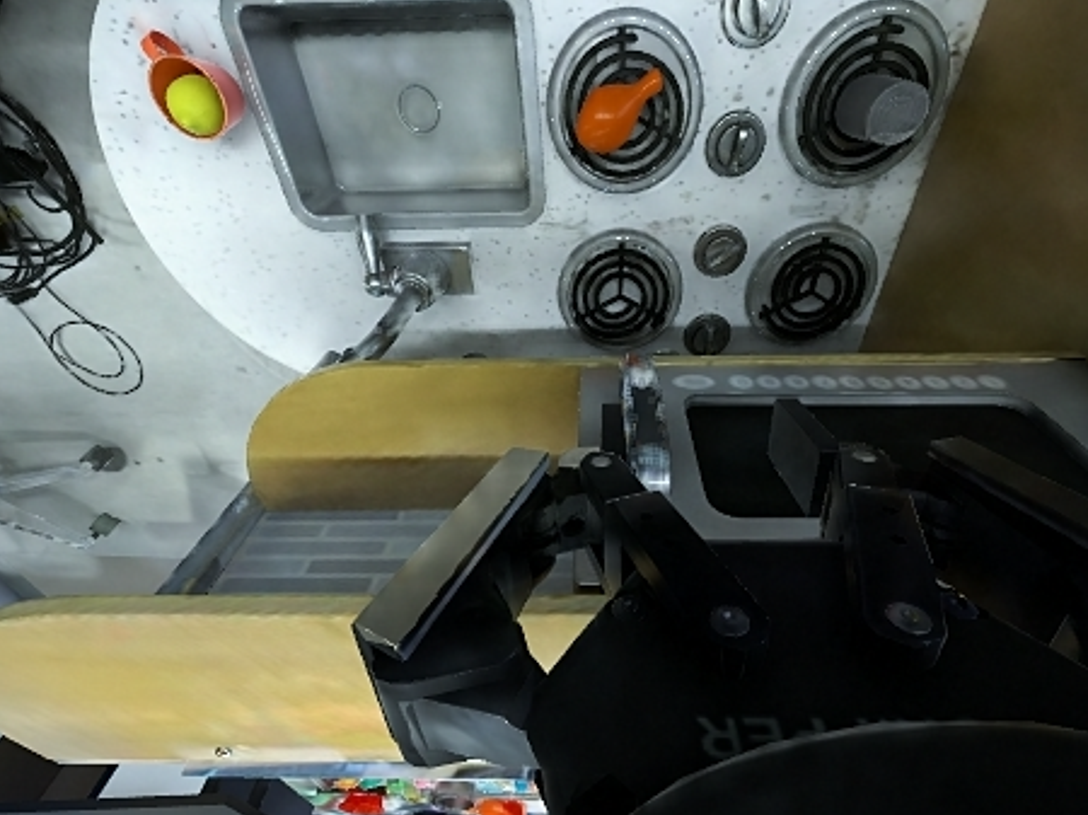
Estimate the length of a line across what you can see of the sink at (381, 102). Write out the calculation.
Actual size ≈ 25.3 cm
Opposite edges: (251, 108), (538, 97)
Size in pixels = √((538 − 251)² + (108 − 97)²) = 287 px
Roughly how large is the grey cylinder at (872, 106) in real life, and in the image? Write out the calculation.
Actual size ≈ 6.8 cm
Opposite edges: (839, 98), (923, 119)
Size in pixels = √((923 − 839)² + (119 − 98)²) = 87 px
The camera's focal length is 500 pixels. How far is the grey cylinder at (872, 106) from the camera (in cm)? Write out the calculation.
Depth = focal length × actual size ÷ size in pixels = 500 × 6.8 ÷ 87 = 39.1 cm
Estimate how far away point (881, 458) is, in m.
0.118
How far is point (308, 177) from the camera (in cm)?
49.4
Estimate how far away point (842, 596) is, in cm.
8.3
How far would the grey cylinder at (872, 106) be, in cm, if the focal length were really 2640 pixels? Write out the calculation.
Depth = focal length × actual size ÷ size in pixels = 2640 × 6.8 ÷ 87 = 206.3 cm
